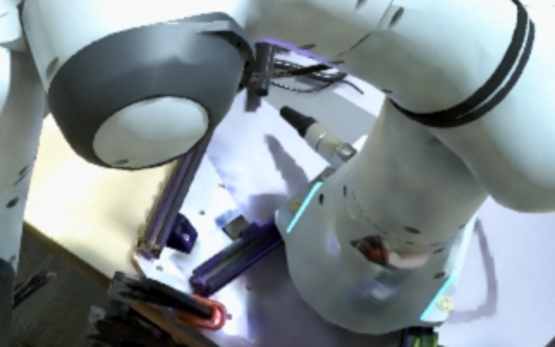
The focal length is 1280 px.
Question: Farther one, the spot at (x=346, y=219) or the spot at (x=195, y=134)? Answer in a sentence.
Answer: Depth comparison of the spot at (x=346, y=219) and the spot at (x=195, y=134): the farther is the spot at (x=346, y=219).

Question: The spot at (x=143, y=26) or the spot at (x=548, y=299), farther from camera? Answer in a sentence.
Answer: Of the two, the spot at (x=143, y=26) and the spot at (x=548, y=299), the farther is the spot at (x=548, y=299).

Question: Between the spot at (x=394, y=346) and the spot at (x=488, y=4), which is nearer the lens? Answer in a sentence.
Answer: Of the spot at (x=488, y=4) and the spot at (x=394, y=346), the one in front from the camera's view is the spot at (x=488, y=4).

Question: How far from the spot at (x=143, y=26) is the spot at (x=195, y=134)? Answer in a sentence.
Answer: The spot at (x=195, y=134) and the spot at (x=143, y=26) sit about 7.2 cm from each other.

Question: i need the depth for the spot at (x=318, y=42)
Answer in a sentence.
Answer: The range from the camera to the spot at (x=318, y=42) is 79.0 cm.

